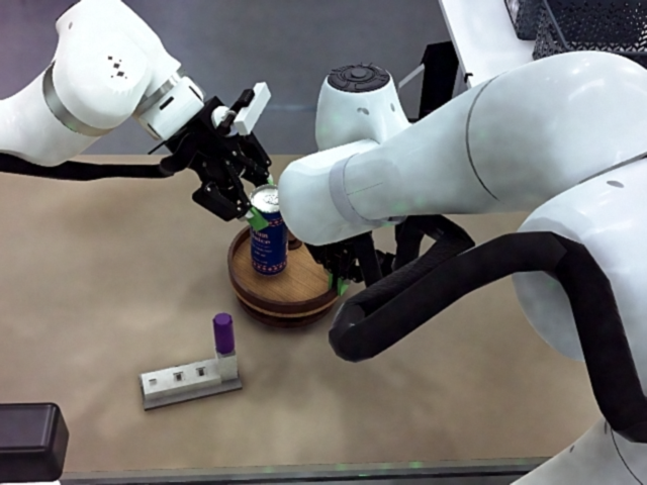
(1) Less than 2 metres between the lens and the light grey block seen at <209, 379>? Reply YES or NO.
Solution: YES
(2) how far the light grey block seen at <209, 379> from the gray plastic basket seen at <631, 55>
Reply in plain English.
Solution: ~0.984 metres
(3) How much distance lies between the spot at pixel <256, 128> and the screwdriver seen at <220, 332>, point to point? Reply in plain English.
Solution: It comes to 1.919 metres.
(4) What's the distance from my viewpoint to the screwdriver seen at <220, 332>? Reply in plain English.
Solution: Around 0.949 metres.
(5) Compute the depth of the gray plastic basket seen at <631, 55> in camera coordinates. Reply in plain English.
Solution: Somewhere near 1.417 metres.
